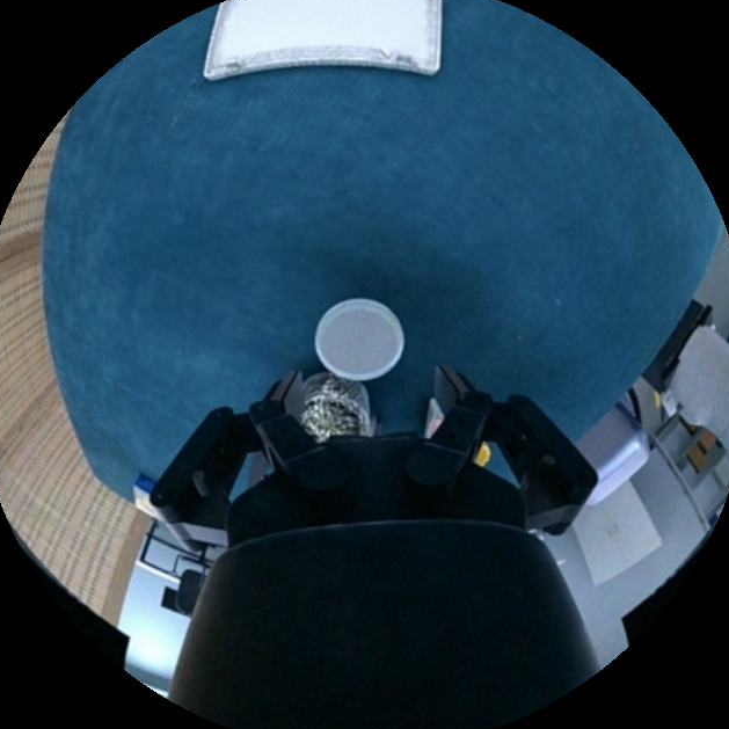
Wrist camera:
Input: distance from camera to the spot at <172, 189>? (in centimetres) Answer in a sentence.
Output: In this image, the depth of the spot at <172, 189> is roughly 11.9cm.
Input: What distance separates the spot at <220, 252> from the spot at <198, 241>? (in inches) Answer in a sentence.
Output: Measured point to point, the spot at <220, 252> and the spot at <198, 241> are 0.8in apart.
